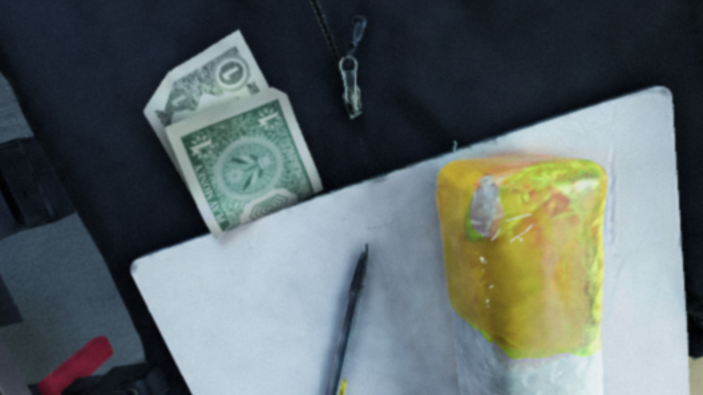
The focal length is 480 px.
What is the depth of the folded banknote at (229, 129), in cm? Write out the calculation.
Actual span ≈ 8.9 cm
Opposite edges: (190, 58), (275, 211)
Apparent span = √((275 - 190)² + (211 - 58)²) = 175 px
Depth = focal length · actual span / apparent span = 480 · 8.9 / 175 = 24.4 cm
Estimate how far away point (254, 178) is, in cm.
25.7
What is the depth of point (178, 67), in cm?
24.6
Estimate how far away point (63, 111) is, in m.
0.25
